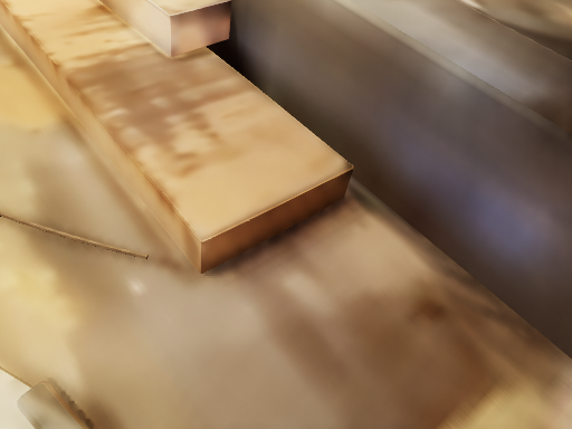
As the crow flies, the spot at [566, 240] to the long wood block at [124, 95] is 15.5 cm.
Measured from the camera, the spot at [362, 97] is 17.1 cm away.
The long wood block at [124, 95] lies at roughly 17.8 cm from the camera.
Taking depth into account, the spot at [188, 117] and the spot at [362, 97] are 6.4 cm apart.
Measured point to point, the spot at [520, 107] and the spot at [198, 140] are 10.2 cm apart.
Measured point to point, the spot at [407, 82] and the spot at [563, 259] are 7.1 cm apart.
